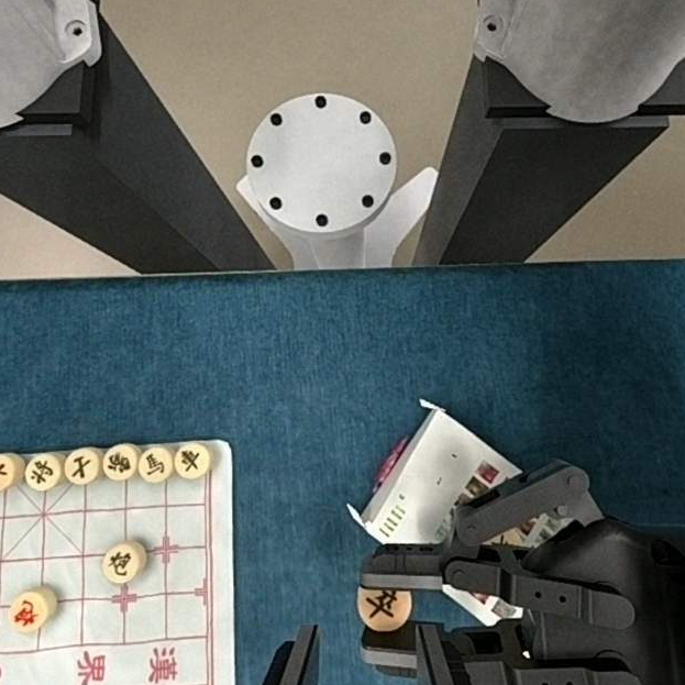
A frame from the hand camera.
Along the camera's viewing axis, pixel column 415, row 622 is sixteen centimetres out.
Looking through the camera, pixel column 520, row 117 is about thirty centimetres away.
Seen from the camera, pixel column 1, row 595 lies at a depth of twenty-six centimetres.
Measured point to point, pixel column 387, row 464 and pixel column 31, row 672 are twenty-eight centimetres apart.
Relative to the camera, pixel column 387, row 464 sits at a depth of twenty-five centimetres.
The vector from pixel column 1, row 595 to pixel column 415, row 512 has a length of twenty-nine centimetres.
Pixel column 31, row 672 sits twenty-five centimetres from the camera.
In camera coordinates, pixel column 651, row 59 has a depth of twenty-four centimetres.
